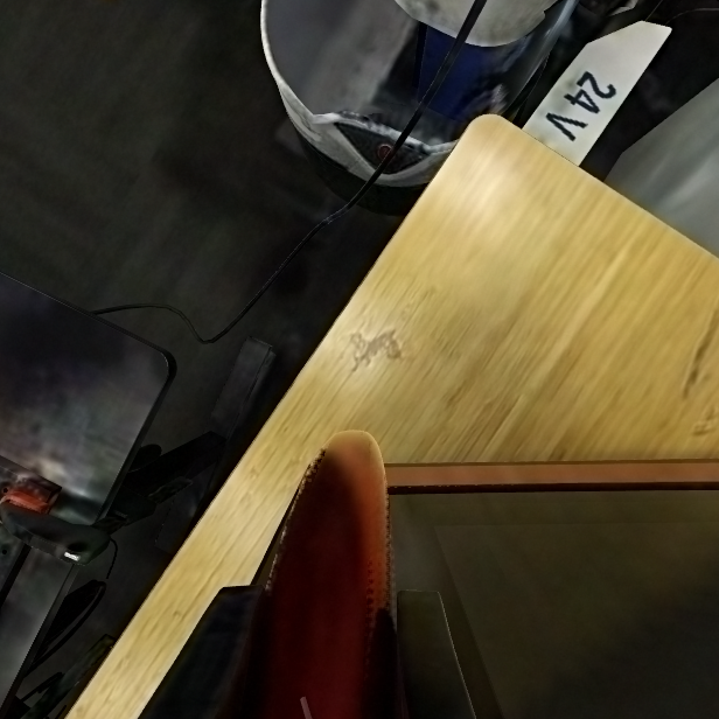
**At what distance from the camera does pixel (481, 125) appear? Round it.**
approximately 0.29 m

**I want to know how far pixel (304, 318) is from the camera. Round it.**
approximately 1.13 m

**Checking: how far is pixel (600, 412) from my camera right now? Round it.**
approximately 0.29 m

